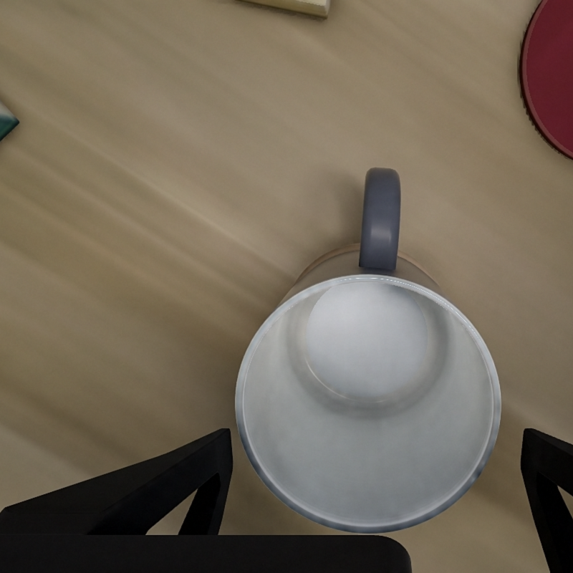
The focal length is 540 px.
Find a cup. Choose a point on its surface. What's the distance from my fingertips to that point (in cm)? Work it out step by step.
Where the fingertips would meet: pixel (376, 446), depth ~ 16.7 cm
Cup: pixel (344, 349), depth ~ 24.4 cm
Ahead = object depth - fingertip depth = 24.4 - 16.7 = 7.7 cm
Right of the fingertips ~ -1.3 cm
Down from the fingertips ~ -2.1 cm
Distance = sqrt(ahead**2 + right**2 + down**2) = sqrt(7.7**2 + (-1.3)**2 + (-2.1)**2) = 8.1 cm
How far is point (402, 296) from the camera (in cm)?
24.0
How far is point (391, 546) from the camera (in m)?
0.084
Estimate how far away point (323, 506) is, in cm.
17.2
